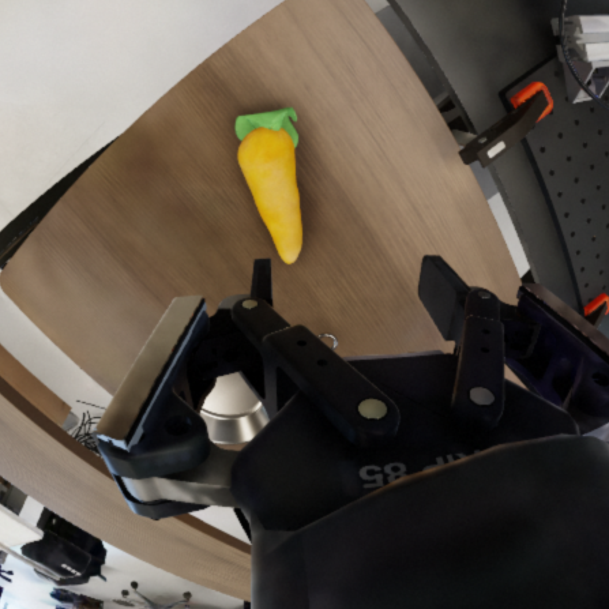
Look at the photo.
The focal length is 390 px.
Q1. I want to know how far the yellow-orange carrot at x=281, y=192 is from the camera.
A1. 277 millimetres

Q2. Tell me: the spot at pixel x=488, y=285 or the spot at pixel x=297, y=111, which is nearer the camera?
A2. the spot at pixel x=297, y=111

Q3. Of the two, the spot at pixel x=536, y=423 and the spot at pixel x=206, y=525, which is closest to the camera?
A3. the spot at pixel x=536, y=423

Q4. What is the depth value of the spot at pixel x=79, y=492?
A4. 309 millimetres

Q5. i need the depth for the spot at pixel x=561, y=491
A5. 37 millimetres

Q6. Compute the norm of the vector from the spot at pixel x=561, y=491 to the yellow-orange carrot at x=281, y=192.
A6. 266 millimetres

Q7. what depth is the spot at pixel x=354, y=425 at
A7. 75 millimetres

